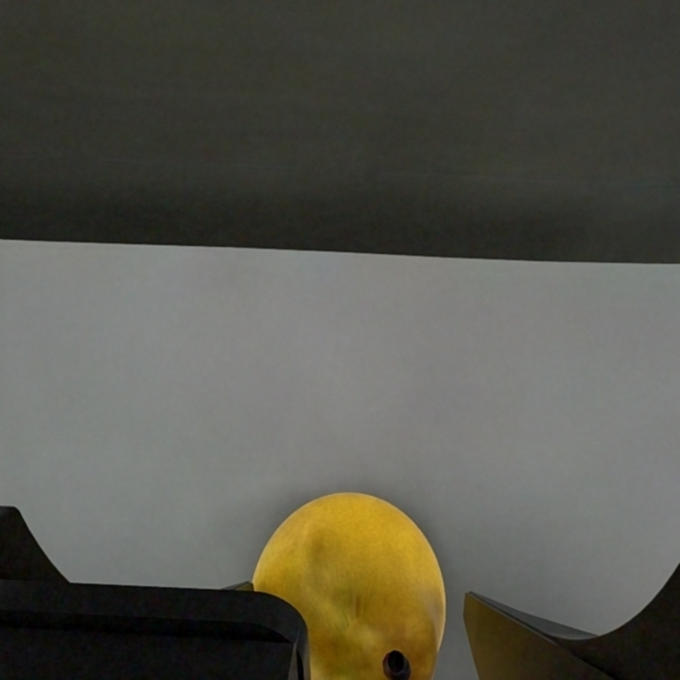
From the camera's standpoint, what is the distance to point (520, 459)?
20.8 cm

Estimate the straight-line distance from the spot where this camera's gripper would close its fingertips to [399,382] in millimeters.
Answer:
110

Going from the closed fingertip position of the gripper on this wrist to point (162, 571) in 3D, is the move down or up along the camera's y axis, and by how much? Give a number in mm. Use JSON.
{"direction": "down", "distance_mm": 19}

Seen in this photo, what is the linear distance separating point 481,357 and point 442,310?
0.118 feet

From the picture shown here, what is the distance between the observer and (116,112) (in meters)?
0.381

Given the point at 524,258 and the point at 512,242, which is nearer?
the point at 512,242

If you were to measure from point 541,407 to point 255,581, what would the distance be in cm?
17.0

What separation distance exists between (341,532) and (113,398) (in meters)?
0.149

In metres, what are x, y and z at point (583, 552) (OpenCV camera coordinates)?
(0.121, 0.106, 0.194)

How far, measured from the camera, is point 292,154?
1.384 feet

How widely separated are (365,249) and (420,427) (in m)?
0.419

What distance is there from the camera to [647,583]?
0.190 meters

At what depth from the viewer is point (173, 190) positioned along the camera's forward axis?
1.590 ft

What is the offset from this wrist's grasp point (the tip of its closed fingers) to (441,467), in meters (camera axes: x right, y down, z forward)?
(0.048, -0.025, 0.067)

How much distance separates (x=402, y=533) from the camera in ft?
0.484

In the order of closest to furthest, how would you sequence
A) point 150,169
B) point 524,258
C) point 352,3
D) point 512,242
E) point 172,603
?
point 172,603
point 352,3
point 150,169
point 512,242
point 524,258

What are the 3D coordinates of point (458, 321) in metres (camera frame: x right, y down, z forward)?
(0.071, -0.011, 0.234)

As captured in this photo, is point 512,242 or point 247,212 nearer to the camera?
point 247,212

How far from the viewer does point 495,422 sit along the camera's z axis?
0.214 m

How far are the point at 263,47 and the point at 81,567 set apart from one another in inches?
14.87

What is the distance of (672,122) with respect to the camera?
0.366m

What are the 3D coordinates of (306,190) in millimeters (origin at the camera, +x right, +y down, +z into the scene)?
(-41, -182, 474)

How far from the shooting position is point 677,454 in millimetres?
211

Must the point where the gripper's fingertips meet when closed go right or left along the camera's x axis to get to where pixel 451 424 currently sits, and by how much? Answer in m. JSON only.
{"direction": "right", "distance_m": 0.055}

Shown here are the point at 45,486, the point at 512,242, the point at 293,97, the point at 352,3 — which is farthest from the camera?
the point at 512,242

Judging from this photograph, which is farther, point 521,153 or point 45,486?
point 521,153

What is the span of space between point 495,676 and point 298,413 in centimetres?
13.6
